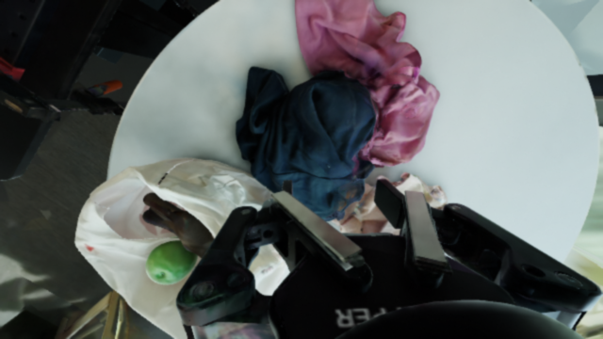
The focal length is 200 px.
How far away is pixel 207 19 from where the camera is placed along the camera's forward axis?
0.289 meters

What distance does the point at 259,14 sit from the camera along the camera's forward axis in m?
0.289

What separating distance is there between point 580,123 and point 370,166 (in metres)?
0.416

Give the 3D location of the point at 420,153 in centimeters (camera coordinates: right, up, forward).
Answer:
(21.9, 2.9, 36.8)

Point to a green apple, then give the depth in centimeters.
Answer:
(168, 254), 34.7 centimeters

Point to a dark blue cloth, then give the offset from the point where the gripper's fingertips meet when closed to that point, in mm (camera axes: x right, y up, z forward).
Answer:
[281, 144], offset (-56, 52, 125)

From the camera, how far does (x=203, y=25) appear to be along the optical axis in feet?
0.956

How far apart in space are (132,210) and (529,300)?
0.512 metres

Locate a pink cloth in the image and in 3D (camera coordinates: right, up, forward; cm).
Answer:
[350, 38], at (7.0, 18.6, 28.3)

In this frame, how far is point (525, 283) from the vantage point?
0.232 ft

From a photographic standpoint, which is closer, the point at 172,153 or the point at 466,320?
the point at 466,320

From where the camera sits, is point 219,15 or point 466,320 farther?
point 219,15

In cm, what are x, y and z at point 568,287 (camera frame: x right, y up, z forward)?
(8.9, -3.9, 6.6)

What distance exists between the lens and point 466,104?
342mm

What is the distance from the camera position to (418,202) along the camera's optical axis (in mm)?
104

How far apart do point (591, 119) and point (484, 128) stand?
192 millimetres

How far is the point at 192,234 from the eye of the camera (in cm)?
31.6

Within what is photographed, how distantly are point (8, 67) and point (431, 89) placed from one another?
577 millimetres

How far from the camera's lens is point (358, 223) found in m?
0.373

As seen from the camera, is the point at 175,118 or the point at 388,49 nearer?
the point at 388,49
